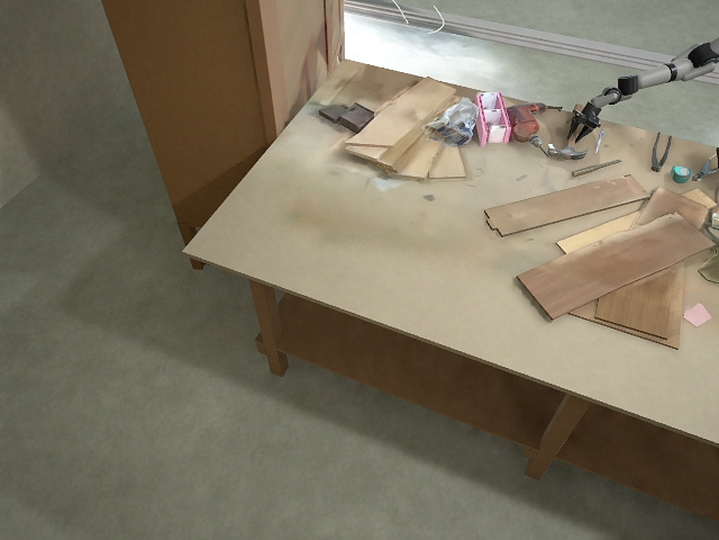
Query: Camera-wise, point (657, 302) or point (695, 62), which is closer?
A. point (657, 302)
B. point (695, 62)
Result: A.
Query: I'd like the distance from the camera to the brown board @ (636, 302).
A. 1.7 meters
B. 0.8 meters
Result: A.
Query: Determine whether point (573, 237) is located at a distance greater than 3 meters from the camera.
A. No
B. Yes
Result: A.
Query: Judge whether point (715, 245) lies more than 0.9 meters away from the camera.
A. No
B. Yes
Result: B.
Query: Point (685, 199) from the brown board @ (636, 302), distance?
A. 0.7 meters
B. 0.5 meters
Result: B.
